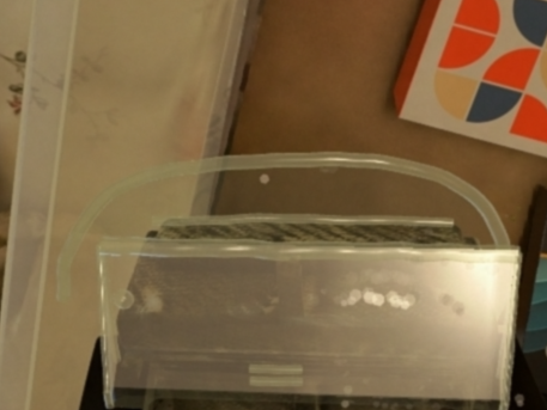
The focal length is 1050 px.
Looking through the camera, the white shaving set box at x=532, y=53 is about 17.2 in away.
The camera sees the spot at pixel x=304, y=86 at a depth of 19.5 in.
The spot at pixel x=307, y=6 sits 18.9 in from the camera.
The spot at pixel x=469, y=35 is at a depth of 17.1 in.
